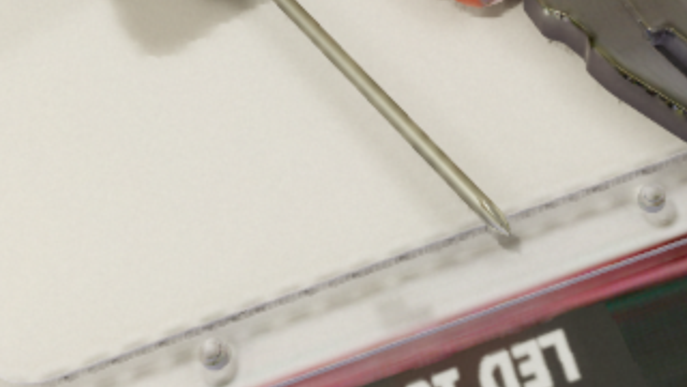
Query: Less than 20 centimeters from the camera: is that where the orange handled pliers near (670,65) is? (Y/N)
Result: Y.
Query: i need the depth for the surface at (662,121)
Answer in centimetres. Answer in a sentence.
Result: The camera's distance to the surface at (662,121) comes out to 17.5 centimeters.
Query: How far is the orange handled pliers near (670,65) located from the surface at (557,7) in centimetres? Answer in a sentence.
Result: The orange handled pliers near (670,65) and the surface at (557,7) sit about 2.8 centimeters from each other.
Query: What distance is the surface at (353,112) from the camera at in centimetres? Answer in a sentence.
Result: The distance between the lens and the surface at (353,112) is 19.5 centimeters.
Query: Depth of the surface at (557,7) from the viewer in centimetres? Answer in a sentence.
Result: The distance between the lens and the surface at (557,7) is 18.3 centimeters.
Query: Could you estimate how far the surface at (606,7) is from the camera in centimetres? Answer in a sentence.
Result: The surface at (606,7) has a depth from the camera of 18.1 centimeters.
